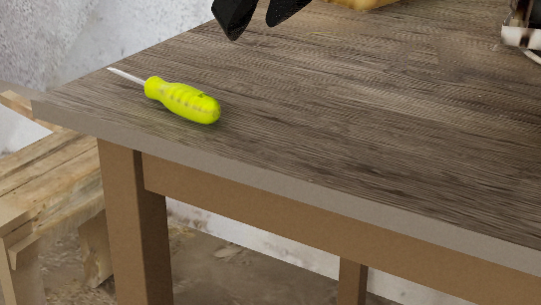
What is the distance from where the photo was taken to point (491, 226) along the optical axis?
492mm

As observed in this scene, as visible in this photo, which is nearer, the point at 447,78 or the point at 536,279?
the point at 536,279

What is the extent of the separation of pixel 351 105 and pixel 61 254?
4.081 ft

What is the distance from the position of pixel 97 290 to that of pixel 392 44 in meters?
1.049

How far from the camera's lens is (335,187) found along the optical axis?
0.537 meters

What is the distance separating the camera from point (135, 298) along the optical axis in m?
0.790

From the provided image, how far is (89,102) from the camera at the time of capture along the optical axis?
0.675 metres

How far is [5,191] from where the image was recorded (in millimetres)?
1206

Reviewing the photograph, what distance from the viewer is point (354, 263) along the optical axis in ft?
4.756

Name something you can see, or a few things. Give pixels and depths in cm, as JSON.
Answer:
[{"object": "neon yellow screwdriver", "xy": [193, 109], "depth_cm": 61.7}, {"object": "white power cord", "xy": [526, 50], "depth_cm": 78.4}]

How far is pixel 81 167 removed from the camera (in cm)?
128.0

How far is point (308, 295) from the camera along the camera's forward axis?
1593 mm

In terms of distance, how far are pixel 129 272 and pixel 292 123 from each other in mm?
276

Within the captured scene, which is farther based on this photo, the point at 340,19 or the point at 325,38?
the point at 340,19

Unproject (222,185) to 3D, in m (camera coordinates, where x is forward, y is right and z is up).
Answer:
(0.664, -0.045, -0.032)

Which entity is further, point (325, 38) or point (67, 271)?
point (67, 271)

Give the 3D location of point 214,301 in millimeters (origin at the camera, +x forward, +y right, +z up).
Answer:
(1573, -125, -334)

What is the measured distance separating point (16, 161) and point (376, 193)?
3.108ft
